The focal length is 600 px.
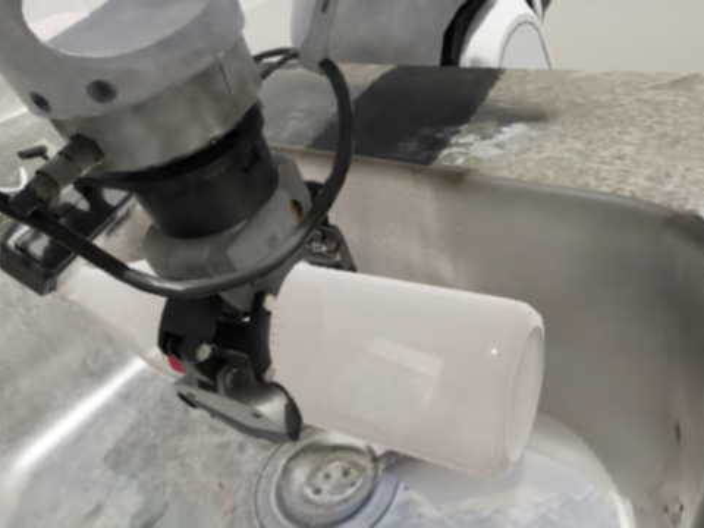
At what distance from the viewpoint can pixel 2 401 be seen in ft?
1.385

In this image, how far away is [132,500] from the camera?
15.07 inches

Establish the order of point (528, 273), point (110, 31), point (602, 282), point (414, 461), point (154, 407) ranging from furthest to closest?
point (154, 407)
point (414, 461)
point (528, 273)
point (602, 282)
point (110, 31)

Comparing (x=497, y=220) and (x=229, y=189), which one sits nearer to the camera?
(x=229, y=189)

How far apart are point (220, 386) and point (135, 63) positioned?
0.465ft

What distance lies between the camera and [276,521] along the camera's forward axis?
0.345m

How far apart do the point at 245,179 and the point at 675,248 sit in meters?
0.169

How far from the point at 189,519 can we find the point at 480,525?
0.171 metres

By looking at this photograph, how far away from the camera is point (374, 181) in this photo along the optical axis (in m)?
0.328

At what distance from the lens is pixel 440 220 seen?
0.312 meters

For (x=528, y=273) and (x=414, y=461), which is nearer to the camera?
(x=528, y=273)

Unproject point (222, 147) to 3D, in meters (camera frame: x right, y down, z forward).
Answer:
(-0.047, -0.043, 0.223)

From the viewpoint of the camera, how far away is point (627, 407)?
29.8cm

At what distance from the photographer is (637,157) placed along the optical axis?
0.872 ft

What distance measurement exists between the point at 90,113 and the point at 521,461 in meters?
0.274

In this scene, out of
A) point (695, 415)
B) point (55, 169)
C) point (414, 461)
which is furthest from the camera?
point (414, 461)

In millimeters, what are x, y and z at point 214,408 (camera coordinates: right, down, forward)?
(-66, 70, 297)

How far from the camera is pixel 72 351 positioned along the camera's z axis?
452mm

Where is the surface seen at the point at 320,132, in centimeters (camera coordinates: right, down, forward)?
(-1.9, -8.3, 37.8)

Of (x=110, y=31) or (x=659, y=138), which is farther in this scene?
(x=659, y=138)

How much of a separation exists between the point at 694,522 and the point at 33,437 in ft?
1.411

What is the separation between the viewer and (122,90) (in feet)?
0.612

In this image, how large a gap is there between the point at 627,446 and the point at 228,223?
23.3 centimetres
